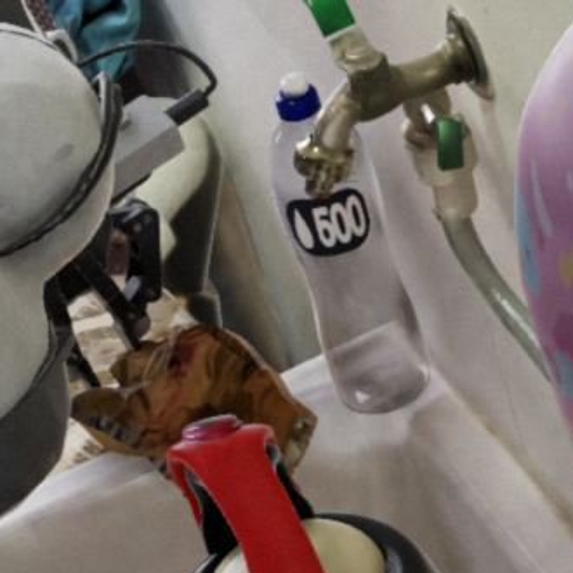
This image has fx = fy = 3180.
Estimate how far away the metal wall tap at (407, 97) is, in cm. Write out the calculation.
Actual size ~ 10.1 cm
Edges: (293, 159), (485, 55)
Size in the image = sqrt((485 - 293)**2 + (159 - 55)**2) = 218 px
Depth = focal length * actual size / size in the image = 3180 * 10.1 / 218 = 147.3 cm
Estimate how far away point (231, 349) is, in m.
1.872
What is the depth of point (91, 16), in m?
2.183
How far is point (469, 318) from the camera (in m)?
1.742
